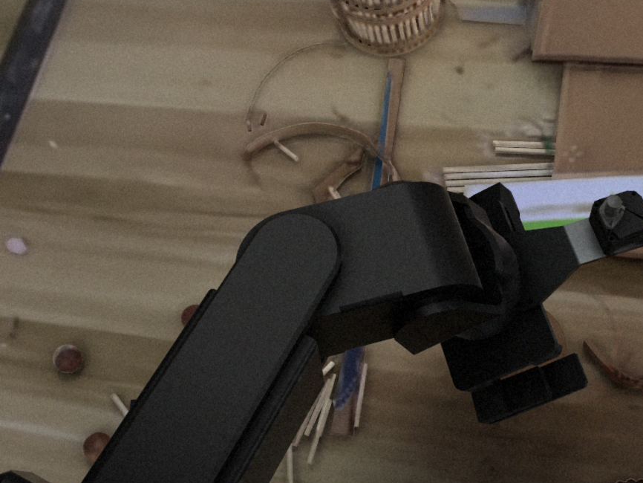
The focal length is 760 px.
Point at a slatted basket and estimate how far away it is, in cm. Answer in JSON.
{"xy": [359, 30], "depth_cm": 70.0}
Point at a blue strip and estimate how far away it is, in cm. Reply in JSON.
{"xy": [344, 394], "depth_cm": 58.4}
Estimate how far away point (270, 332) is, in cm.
32.4
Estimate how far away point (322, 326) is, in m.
0.351
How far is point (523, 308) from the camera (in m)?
0.429
